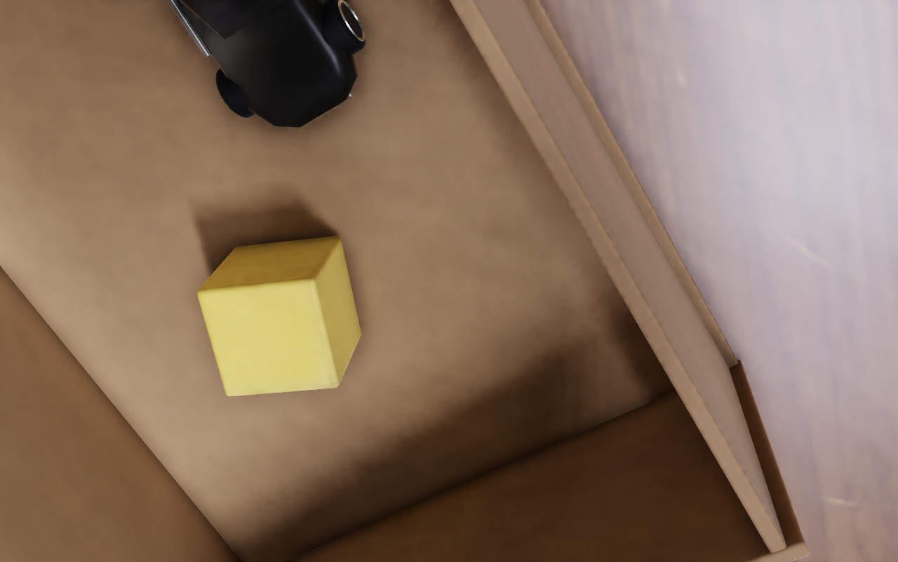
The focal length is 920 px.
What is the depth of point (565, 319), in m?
0.214
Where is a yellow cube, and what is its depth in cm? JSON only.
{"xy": [283, 301], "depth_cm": 19.2}
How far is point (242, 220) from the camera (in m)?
0.214
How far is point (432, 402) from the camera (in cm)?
22.8
